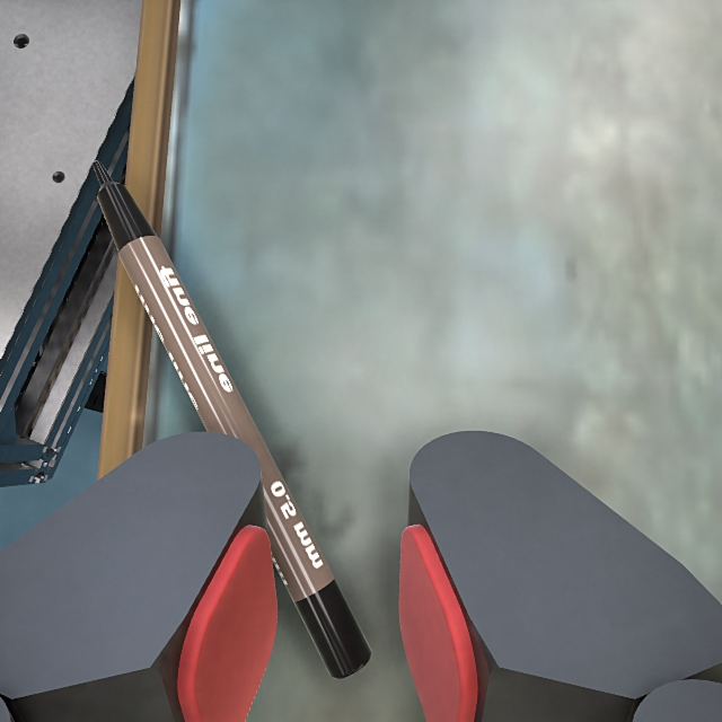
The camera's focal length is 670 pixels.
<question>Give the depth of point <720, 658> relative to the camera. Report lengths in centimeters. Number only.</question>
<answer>8.5</answer>
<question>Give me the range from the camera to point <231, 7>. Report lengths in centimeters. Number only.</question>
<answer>16.7</answer>
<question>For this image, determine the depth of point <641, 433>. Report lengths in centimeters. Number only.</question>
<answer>15.4</answer>
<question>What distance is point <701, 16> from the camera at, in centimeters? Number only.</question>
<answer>16.8</answer>
